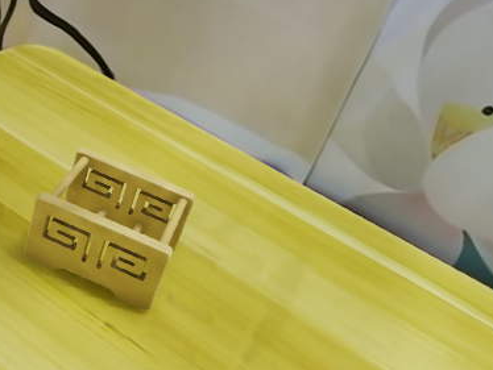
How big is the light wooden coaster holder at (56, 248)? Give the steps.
Physical size ≈ 10.3 cm
Edge pixels: (38, 196), (172, 253)
Apparent size = sqrt((172 - 38)^2 + (253 - 196)^2) = 146 px
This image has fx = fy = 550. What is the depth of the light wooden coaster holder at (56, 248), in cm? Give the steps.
Distance = focal length * physical size / apparent size = 550 * 10.3 / 146 = 38.8 cm
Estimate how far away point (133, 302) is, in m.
0.411
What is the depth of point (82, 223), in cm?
39.2
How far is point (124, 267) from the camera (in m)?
0.399
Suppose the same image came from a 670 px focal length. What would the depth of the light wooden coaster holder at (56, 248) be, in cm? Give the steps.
Distance = focal length * physical size / apparent size = 670 * 10.3 / 146 = 47.3 cm
